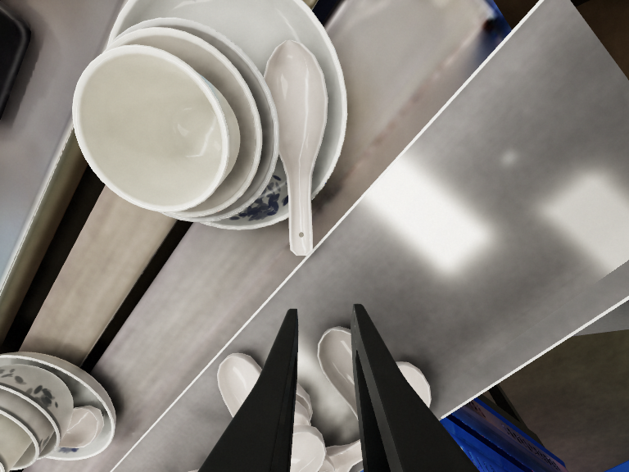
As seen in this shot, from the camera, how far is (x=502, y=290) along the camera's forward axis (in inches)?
7.58

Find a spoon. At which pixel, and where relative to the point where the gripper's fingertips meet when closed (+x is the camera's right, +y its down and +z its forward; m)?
(300, 83), offset (-0.013, -0.127, 0.072)

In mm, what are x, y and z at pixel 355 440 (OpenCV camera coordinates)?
(37, 184, 254)

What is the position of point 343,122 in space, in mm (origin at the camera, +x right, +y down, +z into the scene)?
(18, -72, 178)

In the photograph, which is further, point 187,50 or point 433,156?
point 433,156

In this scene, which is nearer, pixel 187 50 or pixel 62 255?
pixel 187 50

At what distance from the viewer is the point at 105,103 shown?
140 mm

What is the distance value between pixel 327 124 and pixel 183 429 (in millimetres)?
313

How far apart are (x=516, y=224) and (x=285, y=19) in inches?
7.49

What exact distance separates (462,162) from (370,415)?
5.85 inches

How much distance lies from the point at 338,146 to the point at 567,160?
13.3cm

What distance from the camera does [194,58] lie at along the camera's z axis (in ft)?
0.512

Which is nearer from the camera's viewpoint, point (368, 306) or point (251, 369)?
point (368, 306)

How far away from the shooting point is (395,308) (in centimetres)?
20.7

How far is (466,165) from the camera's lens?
171 mm

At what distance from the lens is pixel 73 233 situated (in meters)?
0.272

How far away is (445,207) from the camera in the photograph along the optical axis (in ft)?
0.590

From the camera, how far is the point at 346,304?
0.692ft
